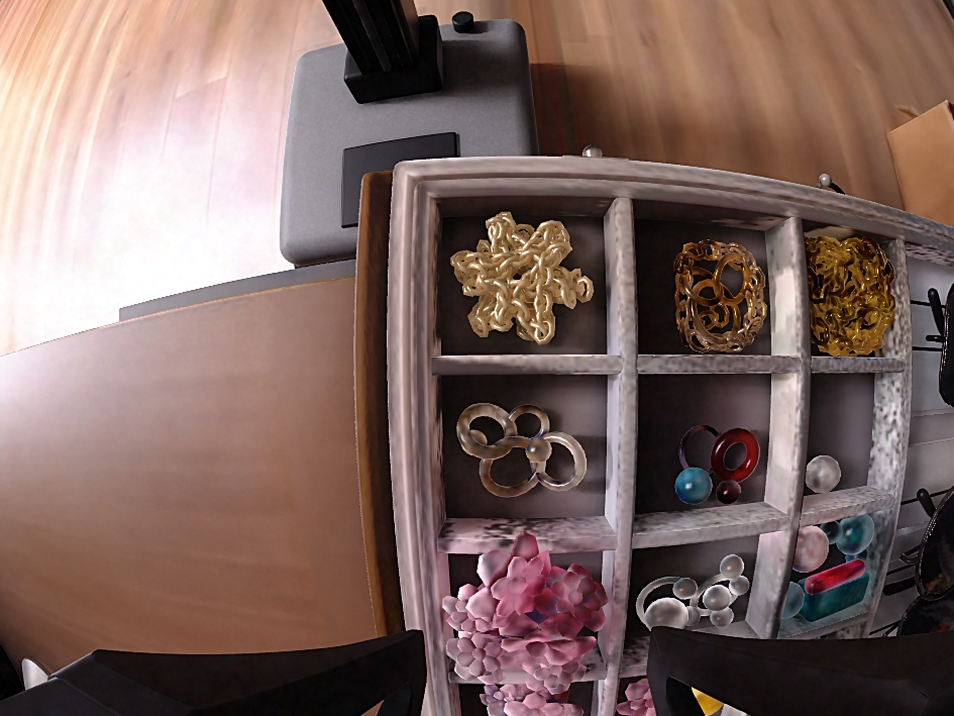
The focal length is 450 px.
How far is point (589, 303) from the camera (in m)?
0.12
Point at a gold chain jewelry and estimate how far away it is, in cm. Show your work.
Position in the image: (522, 300)
Edges: (490, 219), (550, 341)
Size in pixels = sqrt((550 - 490)**2 + (341 - 219)**2) = 136 px
True size ~ 3.6 cm
Distance = focal length * true size / size in pixels = 450 * 3.6 / 136 = 11.9 cm
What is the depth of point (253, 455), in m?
0.17
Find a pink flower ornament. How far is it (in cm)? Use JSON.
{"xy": [502, 630], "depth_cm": 10.1}
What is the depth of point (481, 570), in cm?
9.4
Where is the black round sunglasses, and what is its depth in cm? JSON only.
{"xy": [939, 609], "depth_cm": 10.8}
